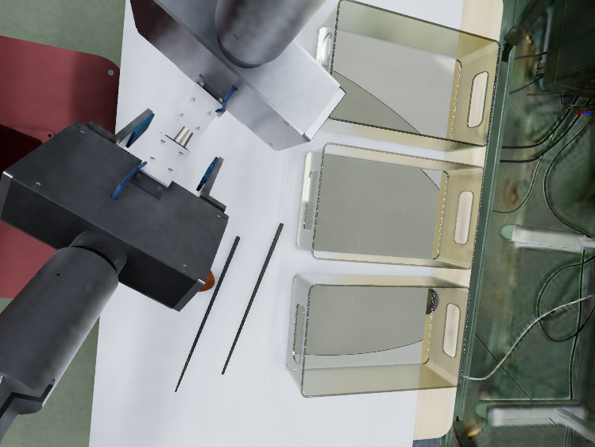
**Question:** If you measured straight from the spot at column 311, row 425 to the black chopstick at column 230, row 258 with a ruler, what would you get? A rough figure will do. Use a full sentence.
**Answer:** The actual distance between the spot at column 311, row 425 and the black chopstick at column 230, row 258 is close to 30 centimetres.

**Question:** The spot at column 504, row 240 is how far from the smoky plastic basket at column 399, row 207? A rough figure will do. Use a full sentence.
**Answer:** The 3D distance between the smoky plastic basket at column 399, row 207 and the spot at column 504, row 240 comes to 108 centimetres.

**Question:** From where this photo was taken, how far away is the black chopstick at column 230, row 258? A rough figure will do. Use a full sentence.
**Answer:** The depth of the black chopstick at column 230, row 258 is 52 centimetres.

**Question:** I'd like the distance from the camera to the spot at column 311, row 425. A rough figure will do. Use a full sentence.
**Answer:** The camera is separated from the spot at column 311, row 425 by 58 centimetres.

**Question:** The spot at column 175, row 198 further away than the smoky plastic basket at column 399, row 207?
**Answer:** Nope

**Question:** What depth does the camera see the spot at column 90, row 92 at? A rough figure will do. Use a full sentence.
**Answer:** From the viewpoint of this photo, the spot at column 90, row 92 is 73 centimetres away.

